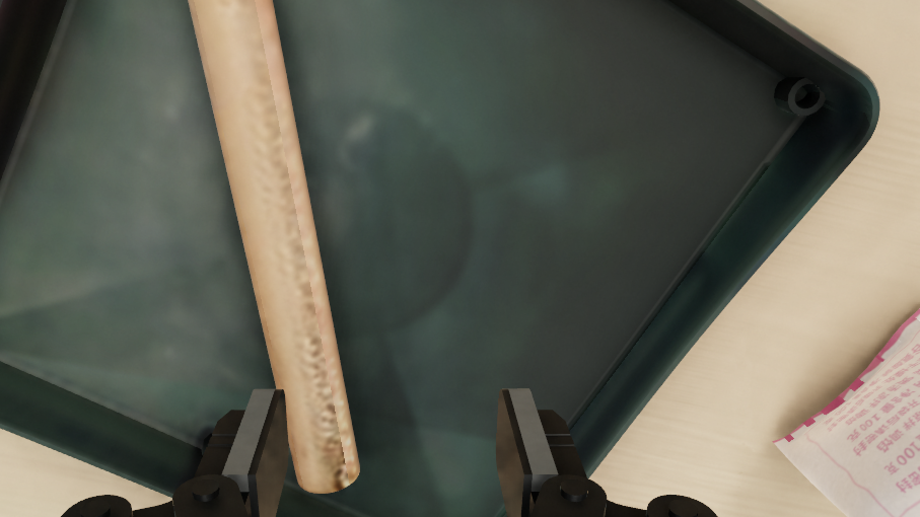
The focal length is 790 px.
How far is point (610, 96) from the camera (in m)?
0.300
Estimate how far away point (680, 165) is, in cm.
31.0
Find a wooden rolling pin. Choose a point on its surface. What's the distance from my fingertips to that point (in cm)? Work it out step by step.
Where the fingertips would meet: pixel (392, 430), depth ≈ 18.8 cm
Wooden rolling pin: pixel (296, 336), depth ≈ 31.1 cm
Forward = object depth − fingertip depth = 31.1 − 18.8 = 12.3 cm
Right of the fingertips ≈ -3.9 cm
Down from the fingertips ≈ -2.0 cm
Straight-line distance = √(forward² + right² + down²) = √(12.3² + (-3.9)² + (-2.0)²) = 13.1 cm
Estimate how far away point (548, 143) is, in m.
0.307
